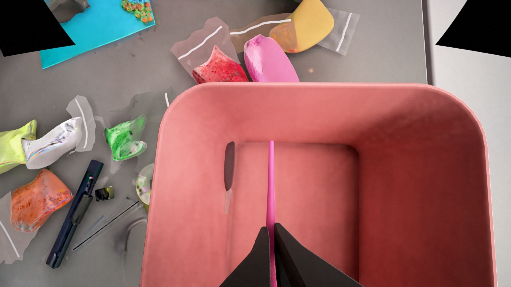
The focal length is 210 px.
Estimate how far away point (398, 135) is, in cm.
13.0
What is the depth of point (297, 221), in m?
0.190
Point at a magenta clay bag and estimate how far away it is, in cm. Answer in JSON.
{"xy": [255, 42], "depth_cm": 19.6}
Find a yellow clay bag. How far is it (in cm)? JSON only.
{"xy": [321, 18], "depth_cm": 20.6}
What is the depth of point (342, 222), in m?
0.185
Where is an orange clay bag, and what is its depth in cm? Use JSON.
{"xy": [14, 235], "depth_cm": 21.9}
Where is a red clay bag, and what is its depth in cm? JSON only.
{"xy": [213, 44], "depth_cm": 21.5}
